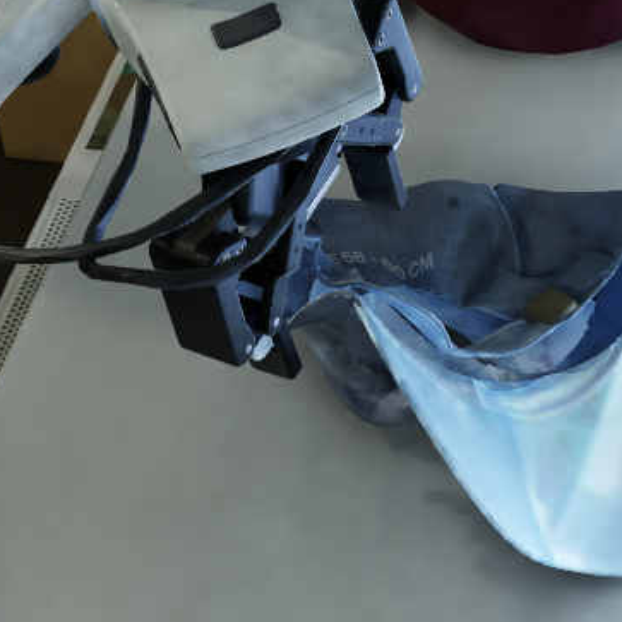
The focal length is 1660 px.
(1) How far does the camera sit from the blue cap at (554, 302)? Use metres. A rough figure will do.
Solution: 0.75 m
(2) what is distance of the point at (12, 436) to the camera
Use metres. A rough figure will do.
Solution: 0.75 m
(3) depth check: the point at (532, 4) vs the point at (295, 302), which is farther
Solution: the point at (532, 4)
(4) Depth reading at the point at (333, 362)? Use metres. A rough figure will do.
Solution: 0.74 m
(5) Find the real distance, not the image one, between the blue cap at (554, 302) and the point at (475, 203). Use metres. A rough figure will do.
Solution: 0.07 m
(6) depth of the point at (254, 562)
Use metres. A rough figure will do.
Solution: 0.69 m
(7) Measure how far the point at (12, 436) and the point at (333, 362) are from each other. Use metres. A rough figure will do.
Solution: 0.15 m
